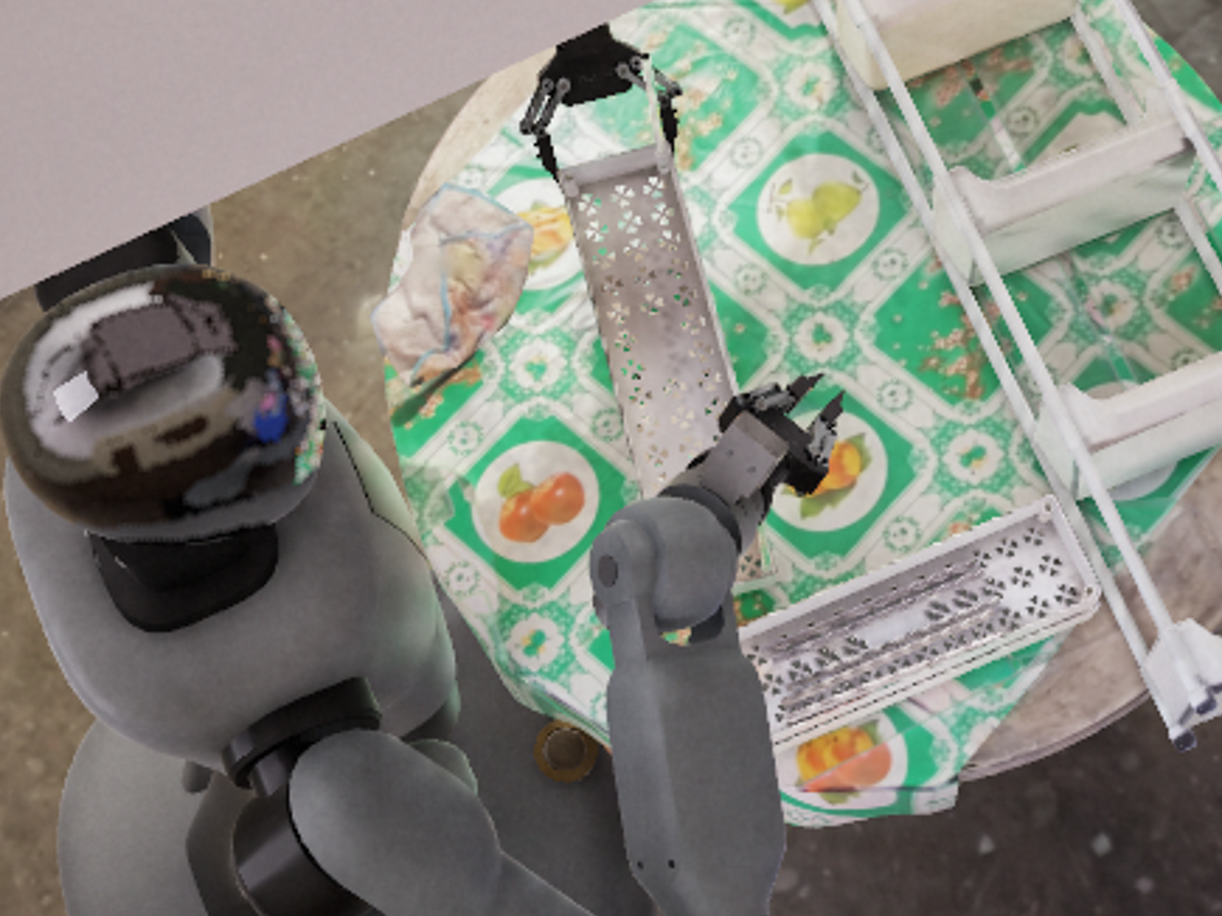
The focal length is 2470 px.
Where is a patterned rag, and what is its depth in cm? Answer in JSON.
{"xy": [431, 330], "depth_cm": 231.2}
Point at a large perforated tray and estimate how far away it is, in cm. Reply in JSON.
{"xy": [655, 330], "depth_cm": 208.5}
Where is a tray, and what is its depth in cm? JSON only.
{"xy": [821, 608], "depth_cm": 215.2}
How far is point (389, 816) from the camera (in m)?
1.486
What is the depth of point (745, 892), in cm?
165.9
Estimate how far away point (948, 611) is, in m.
2.178
